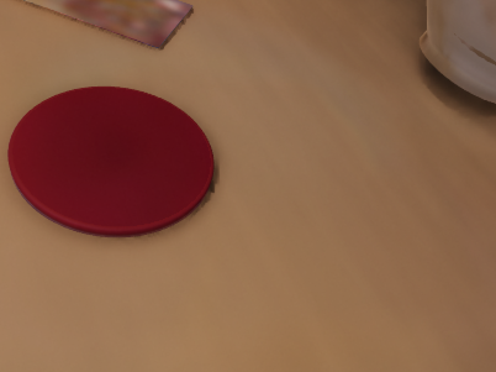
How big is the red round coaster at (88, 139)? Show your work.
True size ~ 8.8 cm
Edges: (8, 161), (214, 161)
Size in pixels = 214 - 8 = 206 px
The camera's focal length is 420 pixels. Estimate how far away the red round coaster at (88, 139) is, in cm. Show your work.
Distance = focal length * true size / size in pixels = 420 * 8.8 / 206 = 17.9 cm
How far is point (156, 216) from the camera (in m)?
0.178
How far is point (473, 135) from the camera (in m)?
0.307
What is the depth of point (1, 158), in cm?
18.0
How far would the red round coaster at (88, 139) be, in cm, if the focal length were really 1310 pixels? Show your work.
Distance = focal length * true size / size in pixels = 1310 * 8.8 / 206 = 56.0 cm
